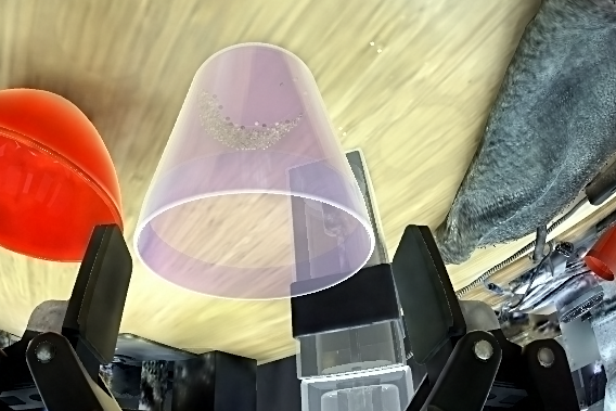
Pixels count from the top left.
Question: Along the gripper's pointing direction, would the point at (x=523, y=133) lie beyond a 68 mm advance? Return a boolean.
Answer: False

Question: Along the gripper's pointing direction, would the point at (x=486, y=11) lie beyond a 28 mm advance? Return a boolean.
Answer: True

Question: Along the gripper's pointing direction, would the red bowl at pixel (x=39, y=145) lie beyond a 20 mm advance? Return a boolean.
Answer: False

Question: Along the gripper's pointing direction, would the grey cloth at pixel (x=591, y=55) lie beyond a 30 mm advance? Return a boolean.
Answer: True

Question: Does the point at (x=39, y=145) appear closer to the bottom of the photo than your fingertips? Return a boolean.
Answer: False.

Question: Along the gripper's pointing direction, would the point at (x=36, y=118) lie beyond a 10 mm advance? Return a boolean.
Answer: True

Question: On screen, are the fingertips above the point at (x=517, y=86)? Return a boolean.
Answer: False.

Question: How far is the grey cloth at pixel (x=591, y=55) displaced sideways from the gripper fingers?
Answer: About 15.7 cm to the right.

